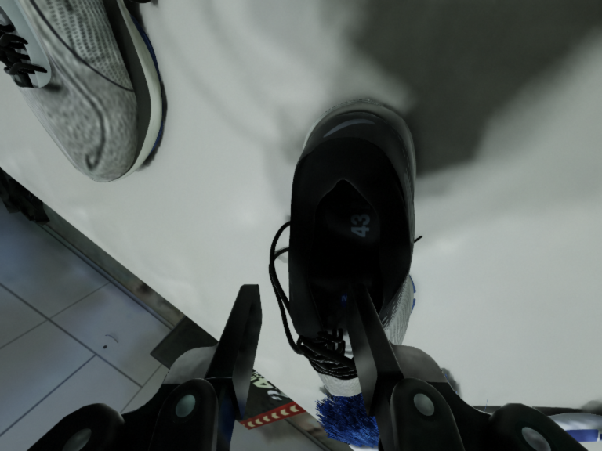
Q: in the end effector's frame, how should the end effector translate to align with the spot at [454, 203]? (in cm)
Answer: Right by 12.5 cm; up by 1.4 cm.
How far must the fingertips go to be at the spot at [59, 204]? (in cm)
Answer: 40.4 cm.
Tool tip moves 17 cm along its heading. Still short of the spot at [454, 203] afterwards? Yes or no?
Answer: No.
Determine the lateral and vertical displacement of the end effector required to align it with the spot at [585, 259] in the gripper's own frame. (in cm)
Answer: Right by 22.3 cm; down by 2.5 cm.
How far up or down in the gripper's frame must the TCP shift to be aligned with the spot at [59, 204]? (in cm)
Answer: Down by 2.8 cm.
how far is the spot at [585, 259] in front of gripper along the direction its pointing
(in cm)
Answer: 6.9 cm.
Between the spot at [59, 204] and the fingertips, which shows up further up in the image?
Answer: The spot at [59, 204].
